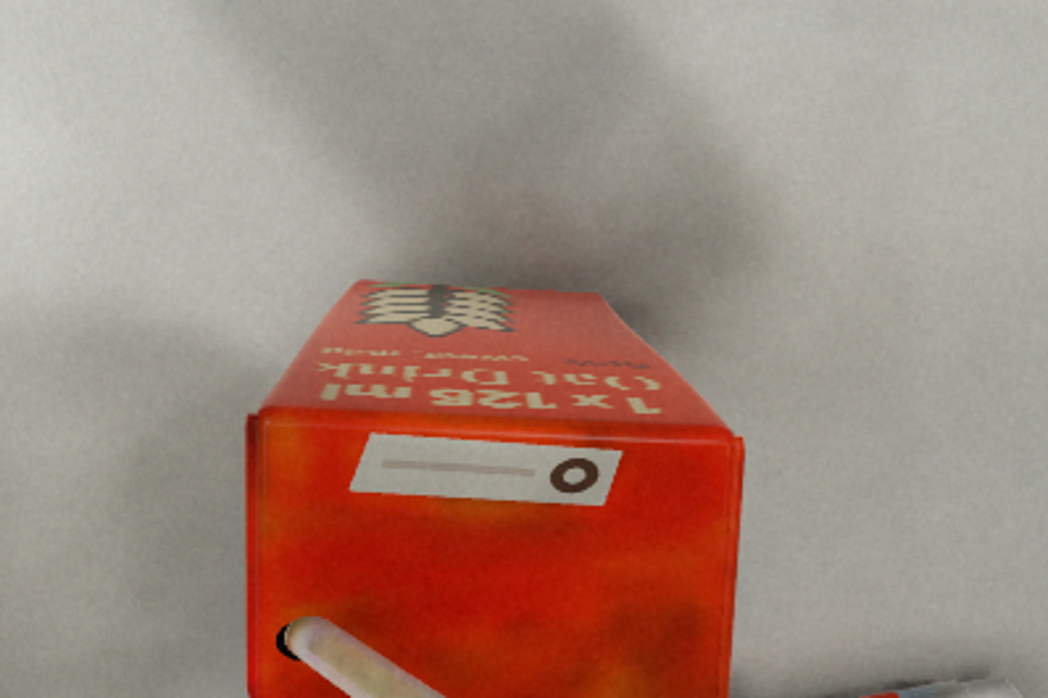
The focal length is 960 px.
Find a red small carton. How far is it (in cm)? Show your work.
Pixel: (551, 478)
Edges: (245, 490), (742, 514)
Span in the image = √((742 − 245)² + (514 − 490)²) = 498 px
Actual span ≈ 4.9 cm
Distance from the camera = focal length × actual span / span in the image = 960 × 4.9 / 498 = 9.4 cm
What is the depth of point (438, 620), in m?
0.10
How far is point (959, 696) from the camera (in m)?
0.18
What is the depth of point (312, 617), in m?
0.10
